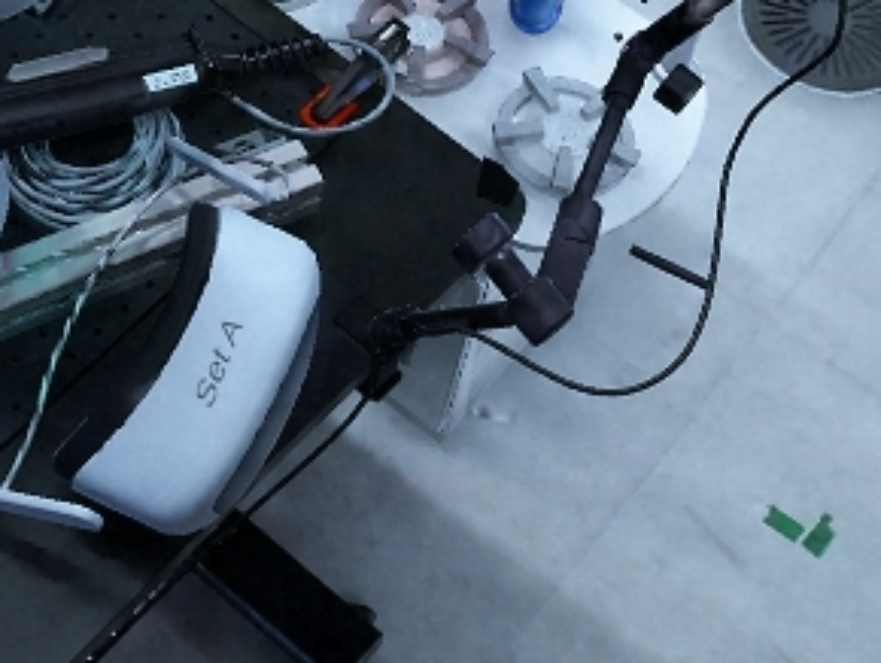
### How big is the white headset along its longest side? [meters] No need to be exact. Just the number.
0.2

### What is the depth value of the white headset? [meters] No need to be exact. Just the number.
1.3

